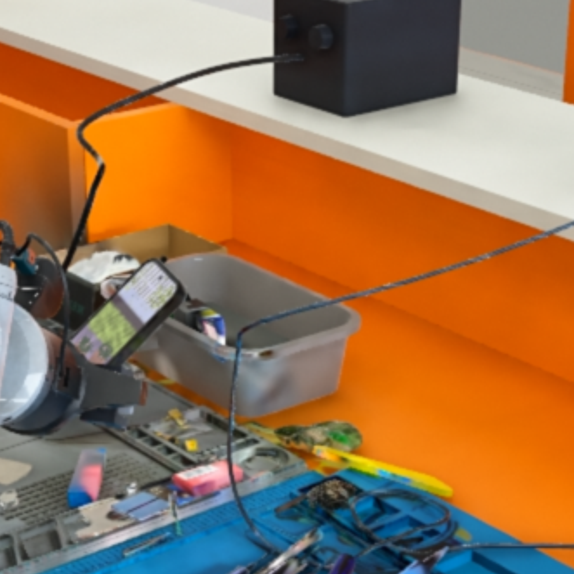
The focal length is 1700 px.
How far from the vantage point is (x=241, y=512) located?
119.9 cm

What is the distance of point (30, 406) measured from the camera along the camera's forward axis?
3.453 feet

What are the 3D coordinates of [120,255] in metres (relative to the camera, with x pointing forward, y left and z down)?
(1.569, 0.153, -0.028)

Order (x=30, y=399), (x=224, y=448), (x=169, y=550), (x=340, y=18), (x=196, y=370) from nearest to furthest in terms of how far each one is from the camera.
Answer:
(x=30, y=399), (x=169, y=550), (x=224, y=448), (x=196, y=370), (x=340, y=18)

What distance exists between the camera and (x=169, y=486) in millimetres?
1259

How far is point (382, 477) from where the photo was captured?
1.26m

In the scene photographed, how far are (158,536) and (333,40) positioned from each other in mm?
577

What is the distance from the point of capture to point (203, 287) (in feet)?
5.11

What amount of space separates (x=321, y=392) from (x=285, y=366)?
57 millimetres

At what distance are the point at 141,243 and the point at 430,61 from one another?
0.33 meters

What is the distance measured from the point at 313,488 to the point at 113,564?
0.556 feet

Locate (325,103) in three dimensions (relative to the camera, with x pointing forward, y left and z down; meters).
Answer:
(1.613, -0.036, -0.172)

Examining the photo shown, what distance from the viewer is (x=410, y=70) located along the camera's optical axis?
1.63 metres

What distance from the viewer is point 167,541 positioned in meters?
1.18

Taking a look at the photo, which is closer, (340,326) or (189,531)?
(189,531)

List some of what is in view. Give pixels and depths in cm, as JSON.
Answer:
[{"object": "phone", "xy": [134, 321], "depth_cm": 135.5}, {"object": "black box", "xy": [391, 21], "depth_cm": 159.9}, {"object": "small elongated container", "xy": [78, 495], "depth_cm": 123.3}]

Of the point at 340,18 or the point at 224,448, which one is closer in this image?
the point at 224,448

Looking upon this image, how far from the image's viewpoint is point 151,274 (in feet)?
4.55
